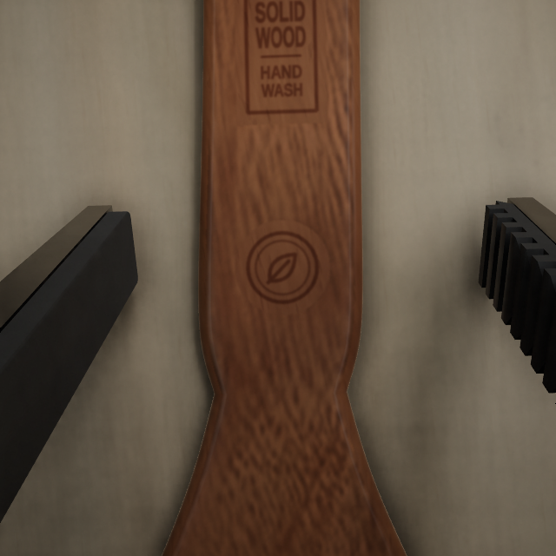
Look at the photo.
The surface at 3,283 and the surface at 240,22: which is further from the camera?
(A) the surface at 3,283
(B) the surface at 240,22
B
Along the viewing direction, how far away is the surface at 208,470?
(A) 199 millimeters
(B) 102 millimeters
B
Now find how far the surface at 240,22 is from the surface at 250,443.
(A) 30 millimeters
(B) 14 millimeters
(C) 141 millimeters
(D) 65 millimeters
D
60 millimeters: is the surface at 552,109 farther than that from the camera?
(A) No
(B) Yes
B
